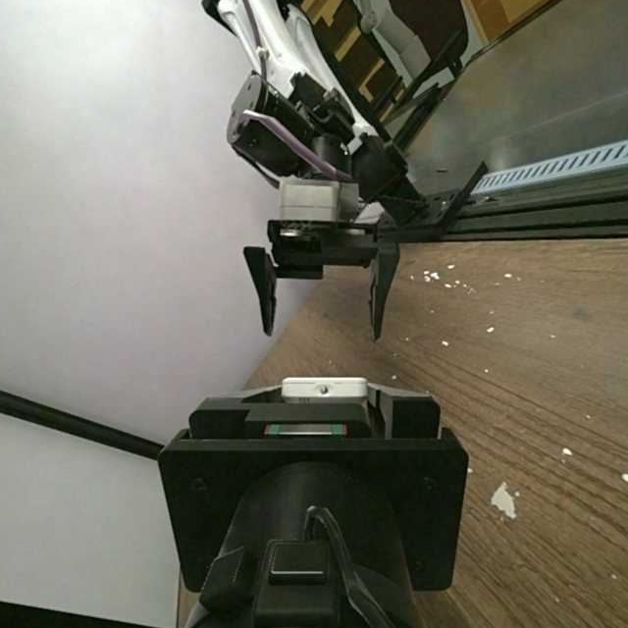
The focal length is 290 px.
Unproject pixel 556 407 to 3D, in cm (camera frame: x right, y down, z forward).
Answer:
(19.6, 7.6, 20.8)

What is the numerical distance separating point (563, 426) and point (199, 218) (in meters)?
0.751

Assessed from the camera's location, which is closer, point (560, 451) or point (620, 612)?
point (620, 612)

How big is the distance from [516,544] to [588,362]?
149 mm

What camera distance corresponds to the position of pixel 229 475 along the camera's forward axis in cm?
9.4

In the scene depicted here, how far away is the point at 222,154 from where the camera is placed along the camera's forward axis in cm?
70.9

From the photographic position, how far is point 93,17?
1.983 feet

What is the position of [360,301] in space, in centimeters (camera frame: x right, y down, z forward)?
(9.3, -1.9, 54.3)

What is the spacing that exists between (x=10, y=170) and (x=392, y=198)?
698 mm

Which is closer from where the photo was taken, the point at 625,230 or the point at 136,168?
the point at 625,230

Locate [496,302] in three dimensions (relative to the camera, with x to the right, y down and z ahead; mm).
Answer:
(208, -11, 310)

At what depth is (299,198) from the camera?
204 millimetres

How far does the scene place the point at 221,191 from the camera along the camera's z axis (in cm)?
72.1

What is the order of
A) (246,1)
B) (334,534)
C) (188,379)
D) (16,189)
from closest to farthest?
(334,534)
(246,1)
(16,189)
(188,379)

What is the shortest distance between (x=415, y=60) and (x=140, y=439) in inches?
65.74

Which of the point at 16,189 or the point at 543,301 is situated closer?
the point at 543,301

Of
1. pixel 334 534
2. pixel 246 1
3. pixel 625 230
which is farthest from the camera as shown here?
pixel 246 1

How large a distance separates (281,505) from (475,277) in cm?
36.9

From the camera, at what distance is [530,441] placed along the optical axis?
0.208 meters

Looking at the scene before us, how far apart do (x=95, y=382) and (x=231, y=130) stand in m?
0.688

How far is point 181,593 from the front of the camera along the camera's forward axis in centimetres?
44.7

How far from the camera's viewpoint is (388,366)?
384mm

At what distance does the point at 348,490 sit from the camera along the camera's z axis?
0.264 feet
